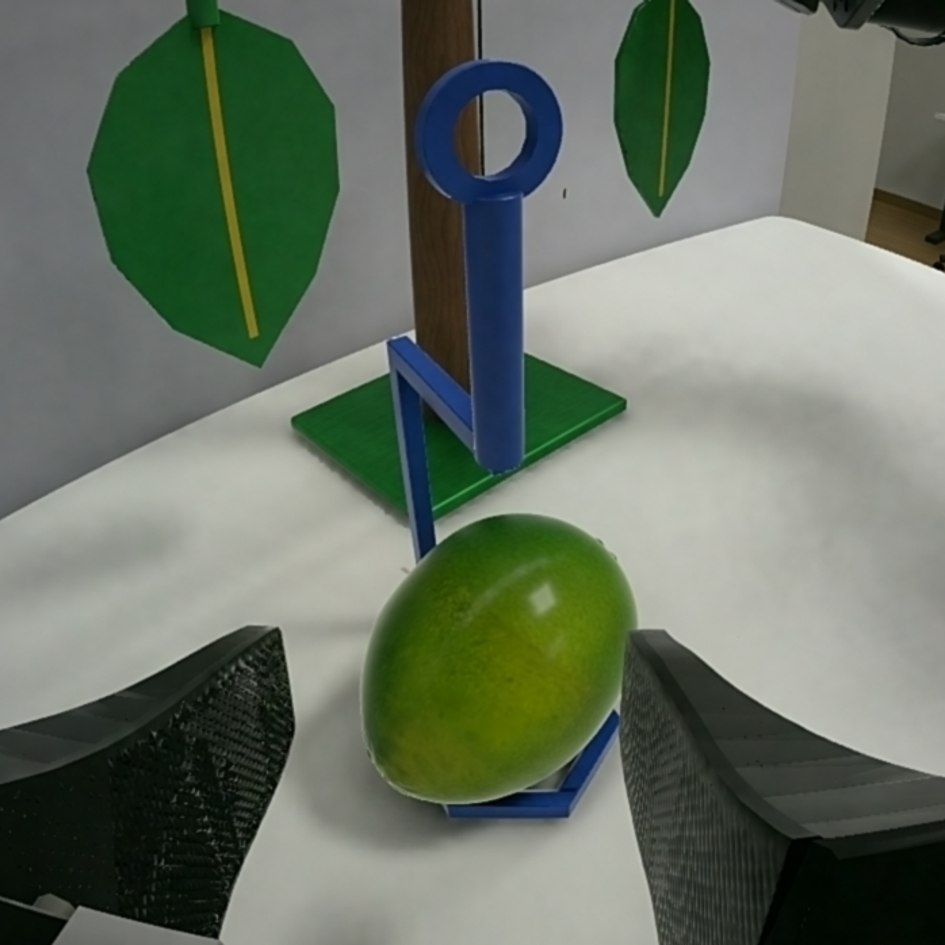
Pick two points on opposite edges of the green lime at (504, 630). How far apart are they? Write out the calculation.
Actual size ≈ 7.6 cm
Opposite edges: (458, 804), (535, 514)
Apparent size = √((535 - 458)² + (804 - 514)²) = 300 px
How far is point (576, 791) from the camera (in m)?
0.18
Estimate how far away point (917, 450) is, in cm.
32.8
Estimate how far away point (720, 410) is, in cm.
35.2
